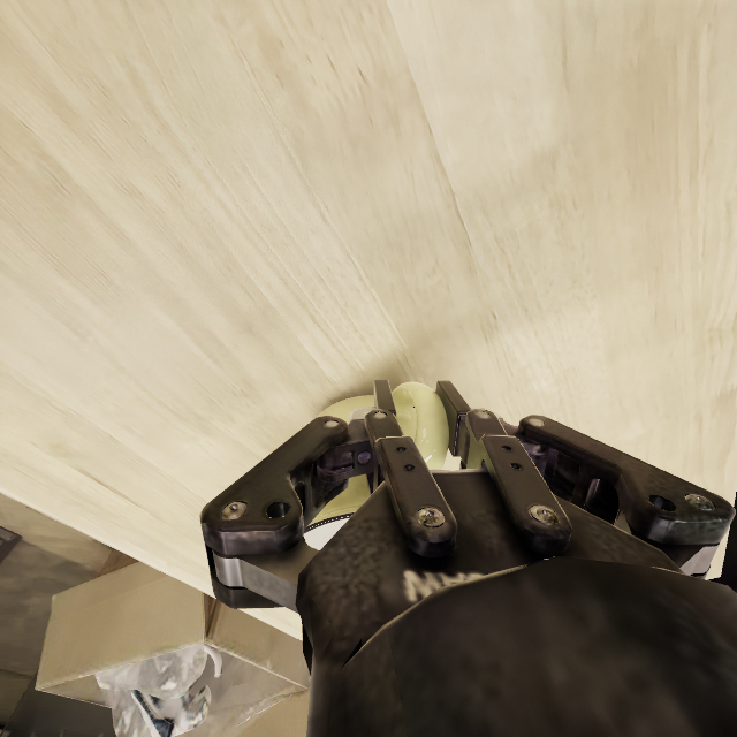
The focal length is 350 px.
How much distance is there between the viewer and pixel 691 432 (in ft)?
0.828

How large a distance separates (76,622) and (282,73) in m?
1.734

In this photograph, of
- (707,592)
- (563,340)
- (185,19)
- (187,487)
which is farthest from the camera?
(187,487)

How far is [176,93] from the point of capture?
129mm

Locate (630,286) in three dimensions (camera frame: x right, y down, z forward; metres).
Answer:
(0.138, -0.043, 0.182)

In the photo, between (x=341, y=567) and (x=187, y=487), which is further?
(x=187, y=487)

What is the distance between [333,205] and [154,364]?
13.6 centimetres

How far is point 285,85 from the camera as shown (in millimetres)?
129

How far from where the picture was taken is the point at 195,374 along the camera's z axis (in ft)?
0.670

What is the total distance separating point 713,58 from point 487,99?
0.084m

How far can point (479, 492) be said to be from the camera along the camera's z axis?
9.4 cm

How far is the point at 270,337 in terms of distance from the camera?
0.192 meters

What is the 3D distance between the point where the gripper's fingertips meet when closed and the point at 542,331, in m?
0.087

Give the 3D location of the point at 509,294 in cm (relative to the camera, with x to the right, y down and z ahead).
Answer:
(7.4, -3.9, 18.2)

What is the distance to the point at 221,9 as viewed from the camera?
11.7cm

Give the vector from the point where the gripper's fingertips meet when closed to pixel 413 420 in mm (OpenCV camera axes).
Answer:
(5, 16, 26)

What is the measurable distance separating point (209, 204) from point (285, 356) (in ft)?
0.274

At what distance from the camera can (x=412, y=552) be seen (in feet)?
0.245

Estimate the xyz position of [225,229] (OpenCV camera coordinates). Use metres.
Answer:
(-0.065, -0.063, 0.158)

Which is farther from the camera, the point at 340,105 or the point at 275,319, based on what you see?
the point at 275,319

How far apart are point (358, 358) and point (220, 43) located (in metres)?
0.143

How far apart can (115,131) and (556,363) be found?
243mm

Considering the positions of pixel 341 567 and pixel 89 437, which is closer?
pixel 341 567

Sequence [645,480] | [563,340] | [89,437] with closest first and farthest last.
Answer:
[645,480] → [563,340] → [89,437]

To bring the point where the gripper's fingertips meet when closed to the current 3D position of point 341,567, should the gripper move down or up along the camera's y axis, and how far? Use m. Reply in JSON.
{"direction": "down", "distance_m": 0.026}

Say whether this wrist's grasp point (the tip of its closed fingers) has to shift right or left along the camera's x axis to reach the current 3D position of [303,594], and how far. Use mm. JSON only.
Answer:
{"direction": "left", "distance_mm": 35}

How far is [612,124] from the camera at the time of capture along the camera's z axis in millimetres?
140
